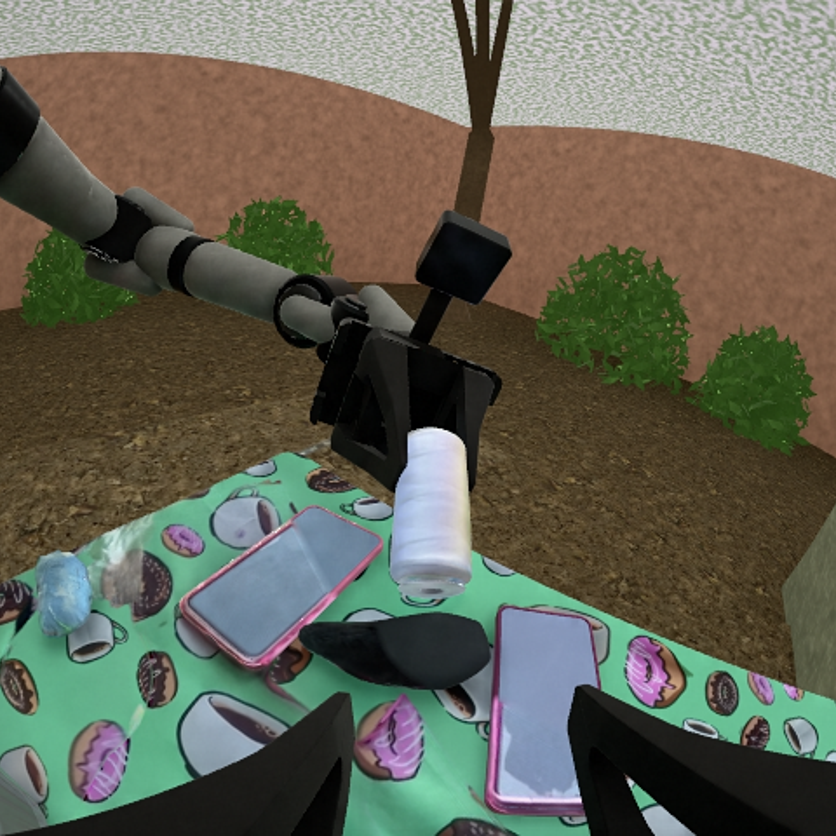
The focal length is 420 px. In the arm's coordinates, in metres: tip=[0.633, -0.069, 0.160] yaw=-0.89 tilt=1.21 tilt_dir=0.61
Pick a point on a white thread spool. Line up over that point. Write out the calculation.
White thread spool: pixel (425, 497)
Going straight down, the gripper lands at: (389, 828)
Gap right in the picture ≈ -0.008 m (measured in the arm's xy plane; from this camera angle, the point appears right of the landing spot)
Gap up in the picture ≈ 0.080 m
Picture right, in the arm's axes = (cos(yaw), sin(yaw)) = (cos(-0.89), sin(-0.89)) = (0.629, -0.777)
Picture up, in the arm's axes = (-sin(yaw), cos(yaw)) = (0.777, 0.629)
Move = gap right × picture right + gap up × picture up = -0.008 × (0.629, -0.777) + 0.080 × (0.777, 0.629) = (0.057, 0.057) m
New position = tip + move = (0.633, -0.069) + (0.057, 0.057) = (0.690, -0.012) m
Length of the move = √(0.057² + 0.057²) = 0.081 m
Already lined up (within 0.02 m)? 0.081 ≥ 0.02, so no
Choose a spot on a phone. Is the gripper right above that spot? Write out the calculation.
Phone: pixel (246, 610)
Going straight down, the gripper lands at: (389, 828)
Gap right in the picture ≈ -0.109 m
Gap up in the picture ≈ 0.134 m
Picture right, in the arm's axes = (cos(yaw), sin(yaw)) = (cos(-0.89), sin(-0.89)) = (0.629, -0.777)
Picture up, in the arm's axes = (-sin(yaw), cos(yaw)) = (0.777, 0.629)
Move = gap right × picture right + gap up × picture up = -0.109 × (0.629, -0.777) + 0.134 × (0.777, 0.629) = (0.036, 0.169) m
New position = tip + move = (0.633, -0.069) + (0.036, 0.169) = (0.669, 0.100) m
Length of the move = √(0.036² + 0.169²) = 0.173 m
Lined up (within 0.02 m)? 0.173 ≥ 0.02, so no
